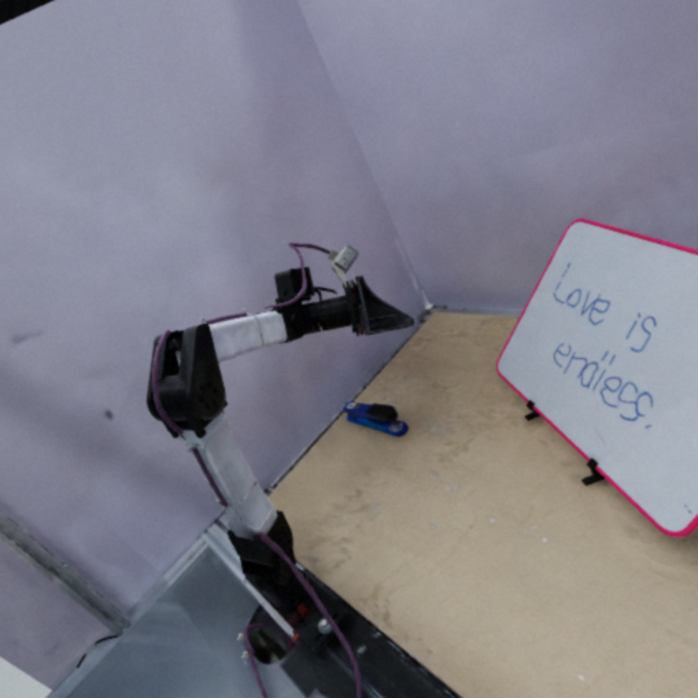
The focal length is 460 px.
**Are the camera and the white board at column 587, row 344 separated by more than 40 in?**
Nope

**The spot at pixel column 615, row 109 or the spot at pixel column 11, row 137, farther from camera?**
The spot at pixel column 615, row 109

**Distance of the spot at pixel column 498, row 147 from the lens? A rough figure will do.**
36 in

